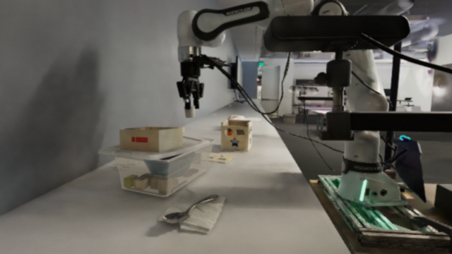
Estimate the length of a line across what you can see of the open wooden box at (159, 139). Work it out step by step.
Physical size ≈ 18.3 cm
Opposite edges: (119, 139), (182, 139)
Apparent size = 182 − 119 = 63 px
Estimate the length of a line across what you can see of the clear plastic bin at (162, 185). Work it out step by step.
Physical size ≈ 30.8 cm
Opposite edges: (120, 179), (208, 163)
Apparent size = √((208 − 120)² + (179 − 163)²) = 89 px
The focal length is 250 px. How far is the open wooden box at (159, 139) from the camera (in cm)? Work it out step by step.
Depth = focal length × physical size ÷ apparent size = 250 × 18.3 ÷ 63 = 72.6 cm
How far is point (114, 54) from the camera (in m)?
1.031
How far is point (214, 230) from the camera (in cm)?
53.7
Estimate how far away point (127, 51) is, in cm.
113.3
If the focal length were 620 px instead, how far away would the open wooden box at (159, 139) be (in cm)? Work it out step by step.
Depth = focal length × physical size ÷ apparent size = 620 × 18.3 ÷ 63 = 180.1 cm
